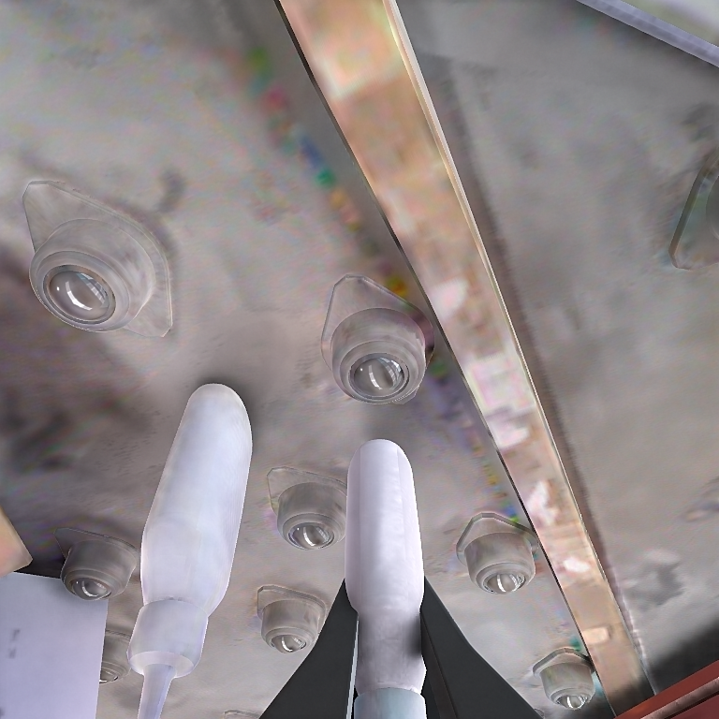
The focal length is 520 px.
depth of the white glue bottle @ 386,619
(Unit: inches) I'd say 4.3 inches.
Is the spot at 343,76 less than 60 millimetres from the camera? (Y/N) N
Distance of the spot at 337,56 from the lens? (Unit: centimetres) Somewhere near 9.0 centimetres.
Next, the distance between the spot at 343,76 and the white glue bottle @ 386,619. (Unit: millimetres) Approximately 106 millimetres.
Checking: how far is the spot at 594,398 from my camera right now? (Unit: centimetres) I'd estimate 16.0 centimetres.
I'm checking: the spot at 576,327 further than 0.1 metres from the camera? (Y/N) Y
